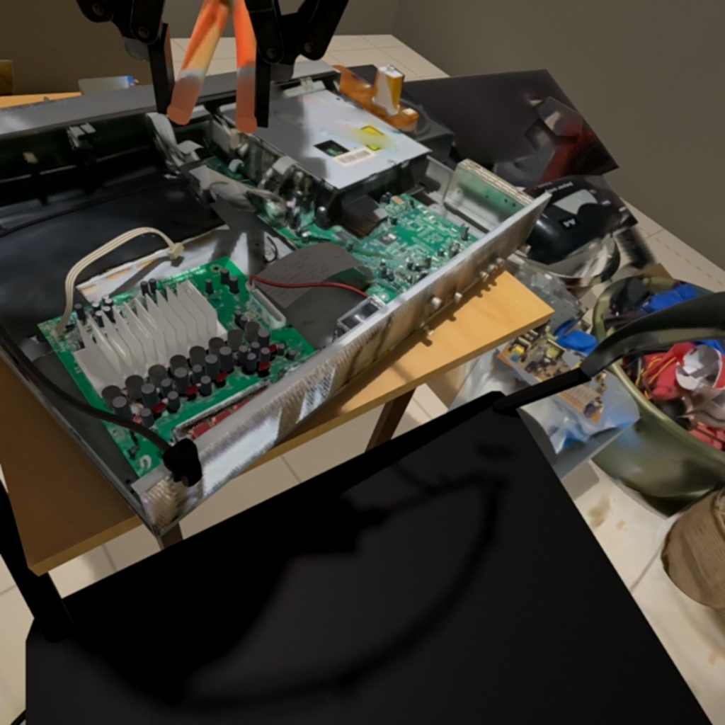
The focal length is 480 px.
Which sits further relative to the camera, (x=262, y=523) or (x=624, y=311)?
(x=624, y=311)

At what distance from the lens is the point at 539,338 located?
80.3 centimetres

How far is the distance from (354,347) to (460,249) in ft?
0.673

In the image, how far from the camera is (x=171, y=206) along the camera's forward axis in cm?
42.3

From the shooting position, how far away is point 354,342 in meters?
0.300

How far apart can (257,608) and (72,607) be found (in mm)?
127

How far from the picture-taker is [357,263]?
0.367 meters

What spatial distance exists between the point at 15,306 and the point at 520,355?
642mm

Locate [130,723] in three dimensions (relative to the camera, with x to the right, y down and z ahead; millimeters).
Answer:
(-147, 228, 303)

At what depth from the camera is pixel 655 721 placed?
36.3cm

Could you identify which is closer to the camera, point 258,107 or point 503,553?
point 258,107

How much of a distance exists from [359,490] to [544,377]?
1.443ft

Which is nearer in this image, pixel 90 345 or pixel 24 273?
pixel 90 345

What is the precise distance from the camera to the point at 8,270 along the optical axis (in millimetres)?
343

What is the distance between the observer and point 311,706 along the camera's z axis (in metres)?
0.327

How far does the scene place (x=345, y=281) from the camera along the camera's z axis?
396 millimetres

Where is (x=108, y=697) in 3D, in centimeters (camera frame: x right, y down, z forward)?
(-16.3, 21.6, 30.8)
